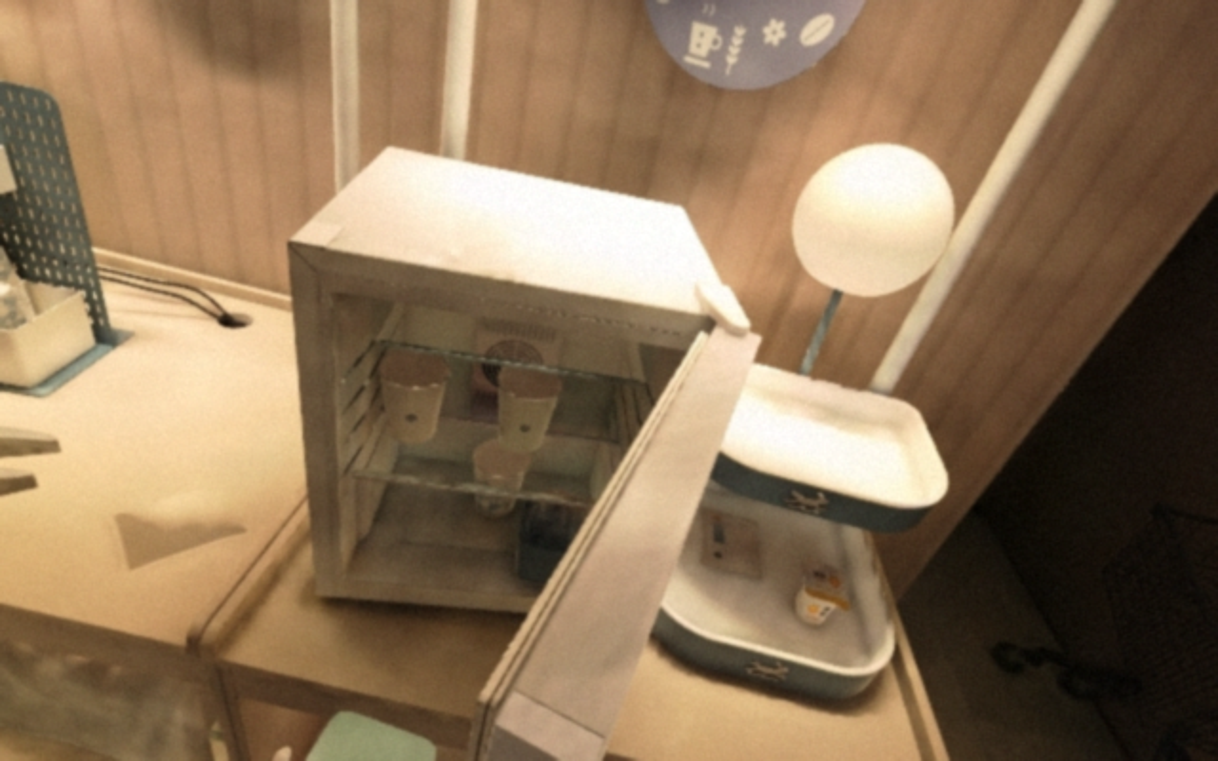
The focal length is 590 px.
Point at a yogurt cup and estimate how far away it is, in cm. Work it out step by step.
Location: (826, 596)
Endpoints: (822, 563), (822, 619)
Apparent size = 619 - 563 = 56 px
Actual size: about 7.5 cm
Depth = focal length * actual size / apparent size = 590 * 7.5 / 56 = 79.0 cm
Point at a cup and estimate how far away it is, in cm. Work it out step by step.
Location: (417, 415)
Endpoints: (382, 393), (441, 403)
Apparent size = sqrt((441 - 382)^2 + (403 - 393)^2) = 60 px
Actual size: about 6.1 cm
Depth = focal length * actual size / apparent size = 590 * 6.1 / 60 = 60.0 cm
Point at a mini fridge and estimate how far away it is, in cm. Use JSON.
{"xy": [531, 265], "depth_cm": 52.2}
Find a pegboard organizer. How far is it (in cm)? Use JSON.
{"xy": [39, 349], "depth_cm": 87.1}
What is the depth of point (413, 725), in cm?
69.6
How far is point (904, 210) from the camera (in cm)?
70.3
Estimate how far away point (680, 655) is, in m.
0.751
